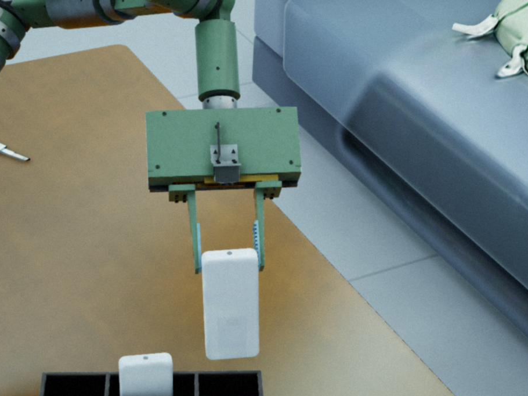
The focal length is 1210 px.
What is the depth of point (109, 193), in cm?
174.9
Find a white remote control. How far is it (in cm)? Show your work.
Pixel: (223, 286)
Endpoints: (203, 305), (258, 303)
Apparent size = sqrt((258 - 203)^2 + (305 - 303)^2) = 55 px
Real size: about 5.5 cm
Distance from the camera = focal length * real size / apparent size = 1210 * 5.5 / 55 = 121.0 cm
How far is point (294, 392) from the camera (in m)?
1.410
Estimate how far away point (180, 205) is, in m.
1.728
